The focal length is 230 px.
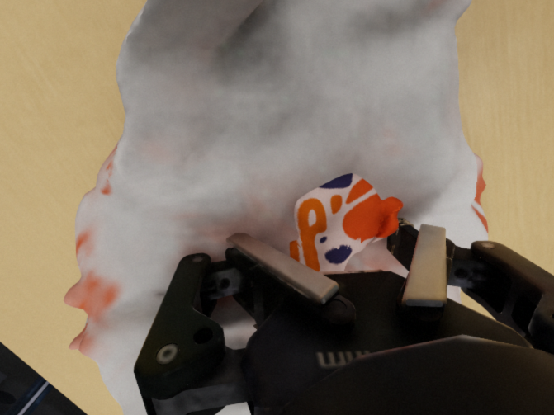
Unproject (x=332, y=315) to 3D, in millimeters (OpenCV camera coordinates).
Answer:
(16, 32, 70)

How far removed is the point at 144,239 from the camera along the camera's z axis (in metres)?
0.110

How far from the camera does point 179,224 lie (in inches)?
4.29

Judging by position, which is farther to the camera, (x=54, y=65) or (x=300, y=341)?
(x=54, y=65)

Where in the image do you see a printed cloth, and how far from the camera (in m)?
[347,202], 0.129 m

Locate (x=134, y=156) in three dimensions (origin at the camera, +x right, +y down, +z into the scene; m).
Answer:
(-0.060, -0.022, 0.095)

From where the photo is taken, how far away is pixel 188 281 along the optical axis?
0.306 ft

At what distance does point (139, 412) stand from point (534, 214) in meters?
0.337

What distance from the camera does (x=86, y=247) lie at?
0.115 meters

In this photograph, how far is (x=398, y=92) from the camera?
0.114m

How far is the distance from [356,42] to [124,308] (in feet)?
0.547

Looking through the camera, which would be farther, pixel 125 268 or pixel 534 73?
pixel 534 73

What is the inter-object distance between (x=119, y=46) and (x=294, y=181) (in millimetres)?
183

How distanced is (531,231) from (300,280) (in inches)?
11.07

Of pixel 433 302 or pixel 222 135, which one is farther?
pixel 222 135

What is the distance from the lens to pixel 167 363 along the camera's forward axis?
6.2 cm

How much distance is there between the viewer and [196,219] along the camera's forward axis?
0.108 m

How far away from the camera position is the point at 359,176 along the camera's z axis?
0.129m
